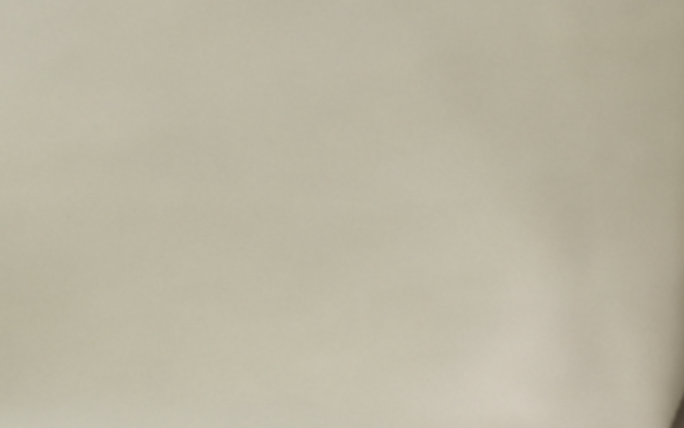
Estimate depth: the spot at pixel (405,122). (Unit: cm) 9.5 centimetres
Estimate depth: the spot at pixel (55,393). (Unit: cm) 11.5 centimetres
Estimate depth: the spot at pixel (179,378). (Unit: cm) 11.4 centimetres
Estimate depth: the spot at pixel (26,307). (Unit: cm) 10.7 centimetres
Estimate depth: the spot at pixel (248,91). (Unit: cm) 9.2 centimetres
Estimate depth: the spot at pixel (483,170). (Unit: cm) 9.8 centimetres
